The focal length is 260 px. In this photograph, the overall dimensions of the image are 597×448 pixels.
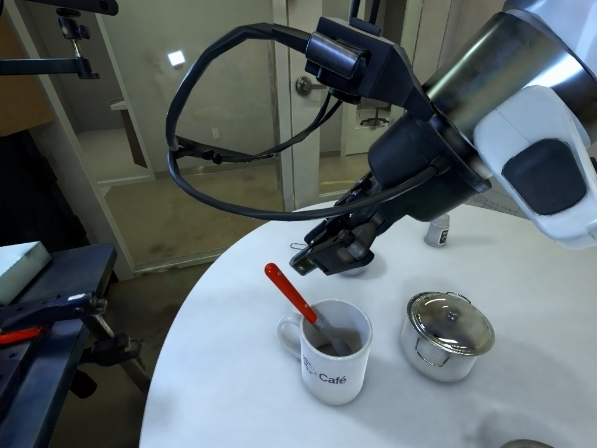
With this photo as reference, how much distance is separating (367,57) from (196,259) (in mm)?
1740

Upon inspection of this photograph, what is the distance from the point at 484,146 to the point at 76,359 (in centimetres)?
43.2

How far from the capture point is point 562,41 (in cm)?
10.9

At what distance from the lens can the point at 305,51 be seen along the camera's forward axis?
10.6 centimetres

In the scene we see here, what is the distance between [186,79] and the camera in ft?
0.383

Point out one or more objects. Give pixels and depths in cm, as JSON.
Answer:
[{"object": "silver lid", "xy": [440, 317], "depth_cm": 32.2}, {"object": "silver pot", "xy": [444, 360], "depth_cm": 29.7}, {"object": "grey container", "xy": [441, 227], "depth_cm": 55.2}, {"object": "red handled fork", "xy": [301, 305], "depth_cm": 29.6}]

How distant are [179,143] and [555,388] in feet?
1.651

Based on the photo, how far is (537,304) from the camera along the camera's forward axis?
1.426ft

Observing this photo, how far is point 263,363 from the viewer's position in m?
0.359

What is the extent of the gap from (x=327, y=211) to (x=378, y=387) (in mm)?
306

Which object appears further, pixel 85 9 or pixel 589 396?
pixel 85 9

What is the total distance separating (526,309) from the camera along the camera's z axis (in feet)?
1.398

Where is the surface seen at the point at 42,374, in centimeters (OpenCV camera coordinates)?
(-26.8, 15.8, 27.0)

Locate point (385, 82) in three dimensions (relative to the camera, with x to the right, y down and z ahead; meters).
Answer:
(0.040, -0.065, 0.118)

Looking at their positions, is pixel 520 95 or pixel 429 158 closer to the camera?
pixel 520 95

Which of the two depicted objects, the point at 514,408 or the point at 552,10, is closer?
the point at 552,10

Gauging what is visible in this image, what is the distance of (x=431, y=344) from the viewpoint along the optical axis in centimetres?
30.9

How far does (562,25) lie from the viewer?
4.23 inches
